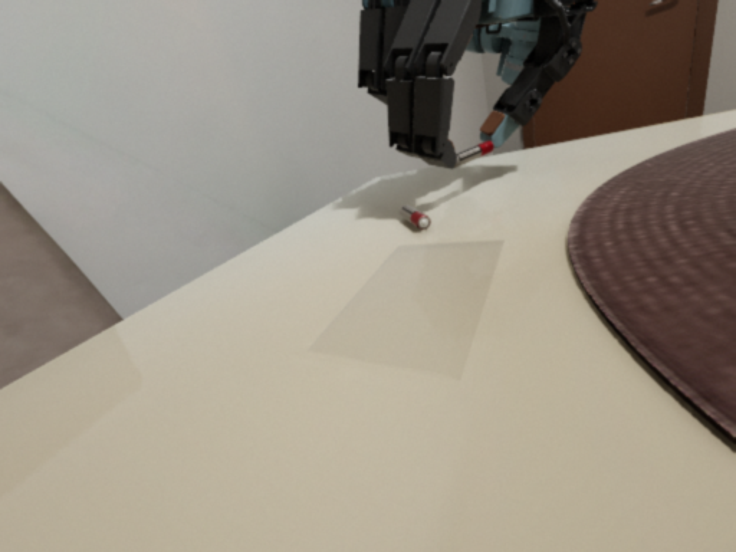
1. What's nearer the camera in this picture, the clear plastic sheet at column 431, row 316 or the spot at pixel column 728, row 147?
the clear plastic sheet at column 431, row 316
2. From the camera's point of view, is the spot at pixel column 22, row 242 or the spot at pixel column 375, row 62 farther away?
the spot at pixel column 22, row 242
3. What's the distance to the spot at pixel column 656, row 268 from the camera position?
about 0.118 m
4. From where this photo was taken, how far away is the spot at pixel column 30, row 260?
about 0.372 m
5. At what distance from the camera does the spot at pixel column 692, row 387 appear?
about 0.076 m
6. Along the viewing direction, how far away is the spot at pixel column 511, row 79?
about 0.422 m
